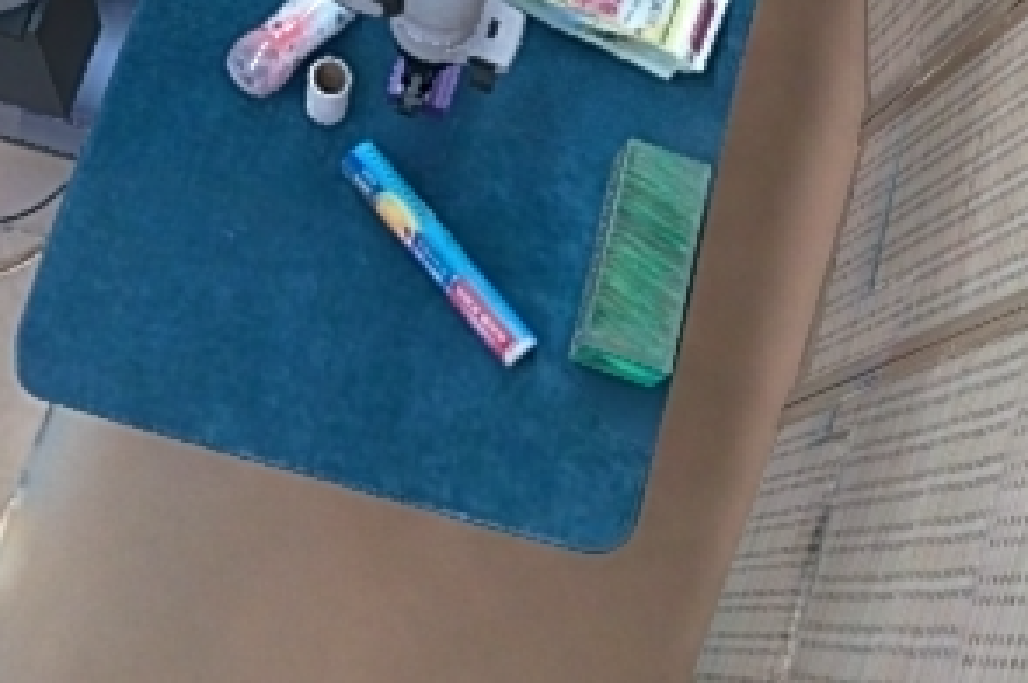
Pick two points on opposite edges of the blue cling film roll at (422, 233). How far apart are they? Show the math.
True size ≈ 29.9 cm
Edges: (352, 150), (523, 355)
Size in the image = √((523 − 352)² + (355 − 150)²) = 267 px
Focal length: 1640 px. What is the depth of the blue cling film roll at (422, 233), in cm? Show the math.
Depth = focal length × true size / size in the image = 1640 × 29.9 / 267 = 183.7 cm
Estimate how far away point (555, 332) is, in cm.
186.5
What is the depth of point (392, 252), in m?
1.862
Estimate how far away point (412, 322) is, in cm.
184.2
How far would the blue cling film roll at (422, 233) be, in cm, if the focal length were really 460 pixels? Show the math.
Depth = focal length × true size / size in the image = 460 × 29.9 / 267 = 51.5 cm
